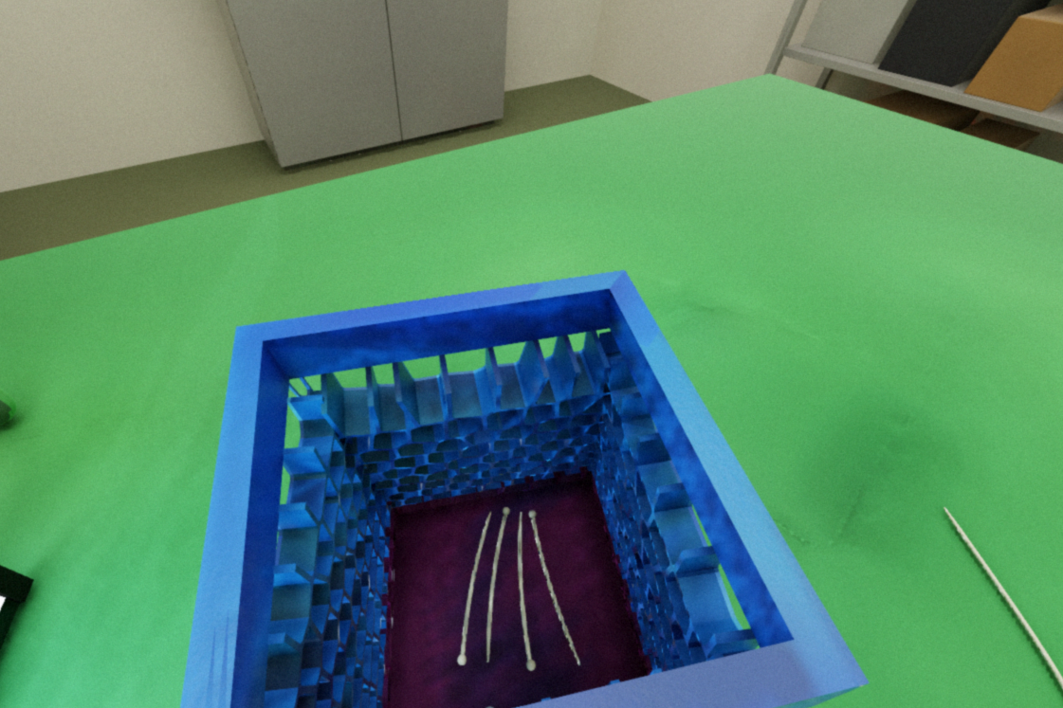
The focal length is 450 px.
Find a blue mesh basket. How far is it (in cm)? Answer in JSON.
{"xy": [401, 497], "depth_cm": 21.7}
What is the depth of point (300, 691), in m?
0.092
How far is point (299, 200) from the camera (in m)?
0.487
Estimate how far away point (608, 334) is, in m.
0.137
